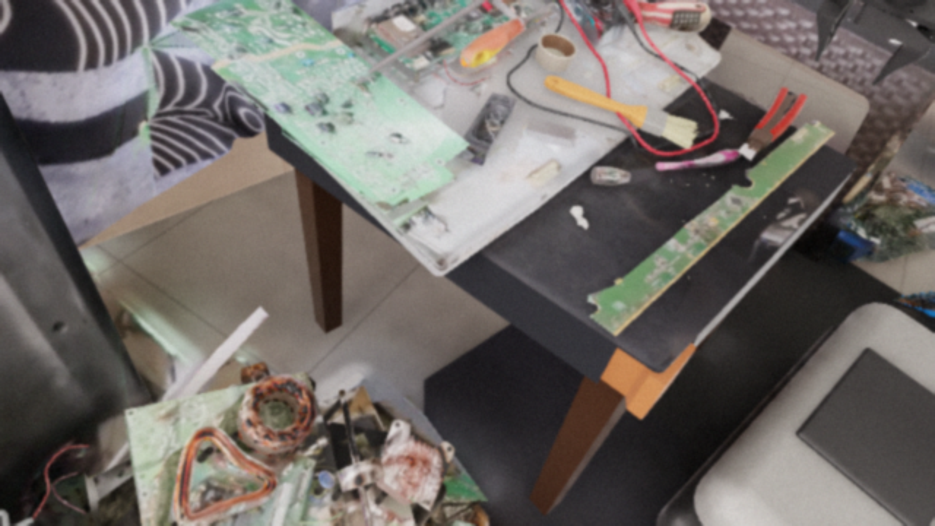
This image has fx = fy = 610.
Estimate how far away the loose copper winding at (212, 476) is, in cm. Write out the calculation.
Real span ~ 8.9 cm
Opposite edges: (177, 476), (277, 476)
Apparent span = 277 - 177 = 100 px
Depth = focal length * real span / apparent span = 610 * 8.9 / 100 = 54.3 cm
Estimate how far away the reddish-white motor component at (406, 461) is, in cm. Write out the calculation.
Real span ~ 7.0 cm
Opposite edges: (385, 452), (443, 476)
Apparent span = sqrt((443 - 385)**2 + (476 - 452)**2) = 63 px
Depth = focal length * real span / apparent span = 610 * 7.0 / 63 = 67.8 cm
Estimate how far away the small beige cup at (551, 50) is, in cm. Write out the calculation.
Real span ~ 4.5 cm
Opposite edges: (537, 43), (572, 61)
Apparent span = sqrt((572 - 537)**2 + (61 - 43)**2) = 39 px
Depth = focal length * real span / apparent span = 610 * 4.5 / 39 = 70.4 cm
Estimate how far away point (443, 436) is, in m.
0.866
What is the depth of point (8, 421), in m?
0.628
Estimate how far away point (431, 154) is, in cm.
53.2
